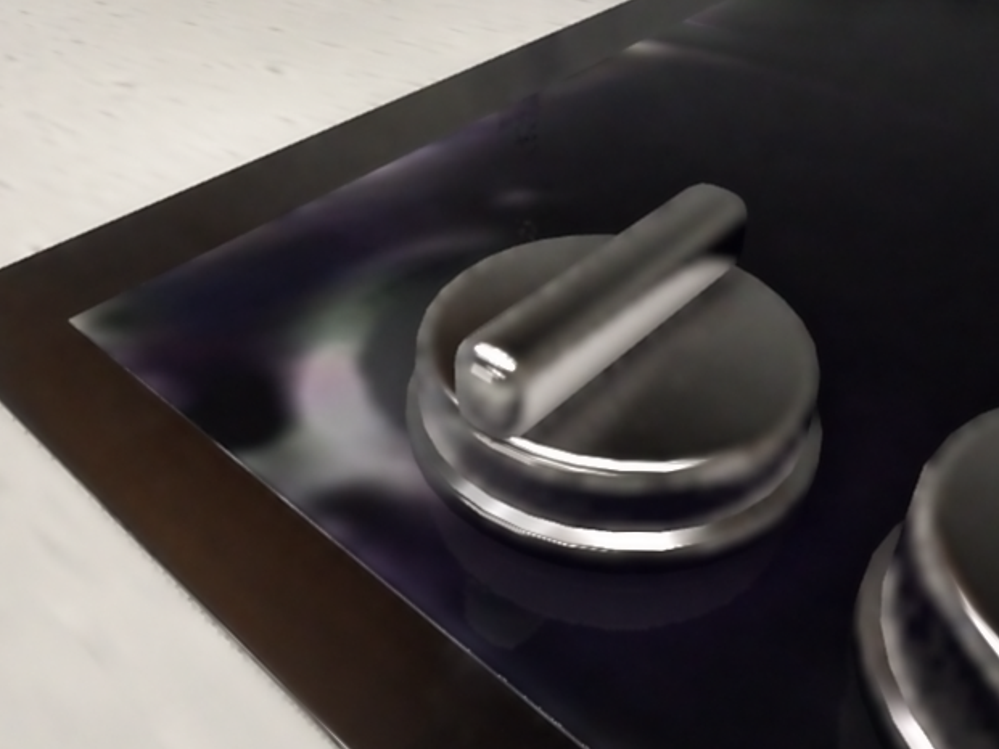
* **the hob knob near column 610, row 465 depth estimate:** 8.0 centimetres
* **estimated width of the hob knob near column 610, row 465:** 4.1 centimetres
